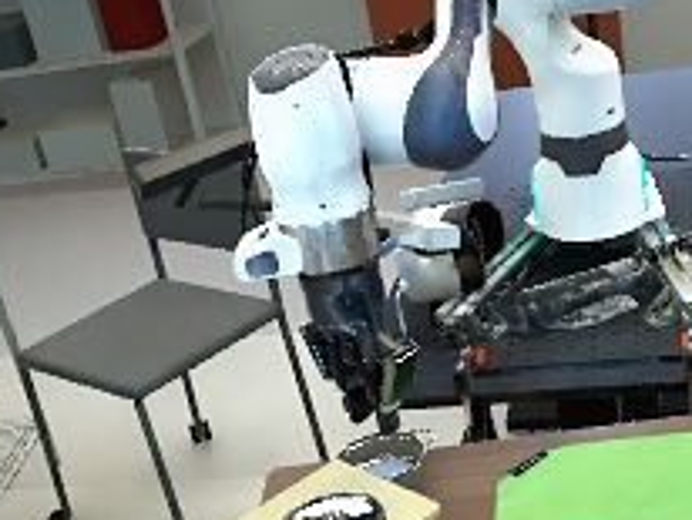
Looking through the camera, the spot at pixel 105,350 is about 2.50 m away.
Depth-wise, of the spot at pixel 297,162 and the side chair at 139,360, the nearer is the spot at pixel 297,162.
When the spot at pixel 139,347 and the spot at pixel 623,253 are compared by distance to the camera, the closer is the spot at pixel 623,253.
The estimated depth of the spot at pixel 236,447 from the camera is 2.98 m.
